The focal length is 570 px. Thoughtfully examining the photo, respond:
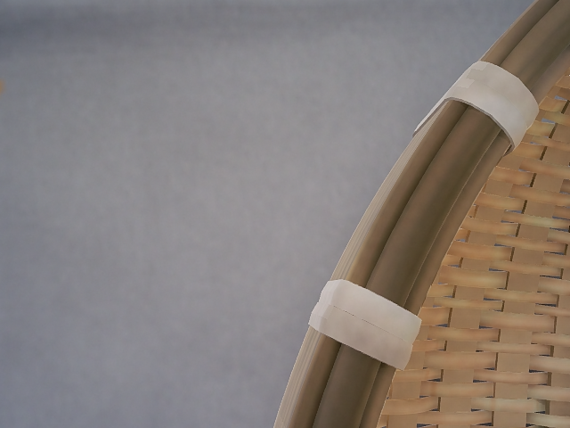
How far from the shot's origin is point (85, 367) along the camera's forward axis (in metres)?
0.154

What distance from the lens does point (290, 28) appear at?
17.8 centimetres

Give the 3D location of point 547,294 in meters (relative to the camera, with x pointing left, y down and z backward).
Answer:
(-0.063, 0.019, -0.138)

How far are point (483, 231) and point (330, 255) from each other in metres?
0.052

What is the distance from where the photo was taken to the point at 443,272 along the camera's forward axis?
12.4cm

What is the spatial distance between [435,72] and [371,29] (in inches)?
0.97

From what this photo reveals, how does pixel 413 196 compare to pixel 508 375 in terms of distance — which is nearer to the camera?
pixel 413 196

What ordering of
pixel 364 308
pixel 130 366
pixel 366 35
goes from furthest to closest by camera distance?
pixel 366 35 → pixel 130 366 → pixel 364 308

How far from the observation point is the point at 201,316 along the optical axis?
0.160 meters

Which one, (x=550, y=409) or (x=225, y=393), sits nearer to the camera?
(x=550, y=409)

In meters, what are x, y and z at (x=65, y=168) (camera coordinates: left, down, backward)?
(0.063, -0.013, -0.164)

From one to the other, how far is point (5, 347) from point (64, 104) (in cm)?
7.0

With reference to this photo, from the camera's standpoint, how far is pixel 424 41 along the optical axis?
183 millimetres

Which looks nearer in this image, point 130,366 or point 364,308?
point 364,308

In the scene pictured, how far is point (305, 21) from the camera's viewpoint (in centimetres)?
17.8

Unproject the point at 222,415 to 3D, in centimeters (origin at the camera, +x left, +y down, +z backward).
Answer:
(1.7, 5.5, -15.6)

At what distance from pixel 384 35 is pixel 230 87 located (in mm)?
53

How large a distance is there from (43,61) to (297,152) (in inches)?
3.14

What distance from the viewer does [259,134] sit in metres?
0.172

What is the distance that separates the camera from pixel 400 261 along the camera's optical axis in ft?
0.202

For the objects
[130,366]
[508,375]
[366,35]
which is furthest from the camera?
[366,35]

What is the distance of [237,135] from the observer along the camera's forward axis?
0.171 metres

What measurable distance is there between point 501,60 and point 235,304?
110mm
